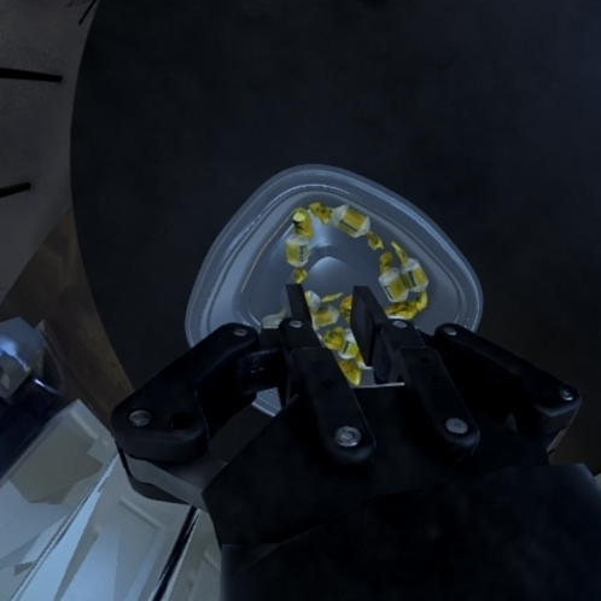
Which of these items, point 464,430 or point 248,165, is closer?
point 464,430

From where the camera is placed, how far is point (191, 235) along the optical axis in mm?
274

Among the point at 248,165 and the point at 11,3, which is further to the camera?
the point at 11,3

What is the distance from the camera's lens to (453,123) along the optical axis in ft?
0.722

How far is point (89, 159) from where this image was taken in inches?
10.04

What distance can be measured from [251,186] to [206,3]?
0.474ft

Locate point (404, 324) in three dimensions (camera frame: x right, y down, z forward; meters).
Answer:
(0.038, 0.009, 0.130)

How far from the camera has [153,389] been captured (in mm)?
86

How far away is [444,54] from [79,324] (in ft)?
4.734

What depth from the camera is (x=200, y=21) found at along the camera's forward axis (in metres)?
0.205

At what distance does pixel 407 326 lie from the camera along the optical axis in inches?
5.07

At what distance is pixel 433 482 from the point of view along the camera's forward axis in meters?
0.069

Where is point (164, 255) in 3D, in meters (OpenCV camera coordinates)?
(-0.109, -0.036, 0.283)

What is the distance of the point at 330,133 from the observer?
0.233m

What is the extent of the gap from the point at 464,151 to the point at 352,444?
22.8 centimetres

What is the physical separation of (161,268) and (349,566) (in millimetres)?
285

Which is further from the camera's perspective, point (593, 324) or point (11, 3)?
point (11, 3)
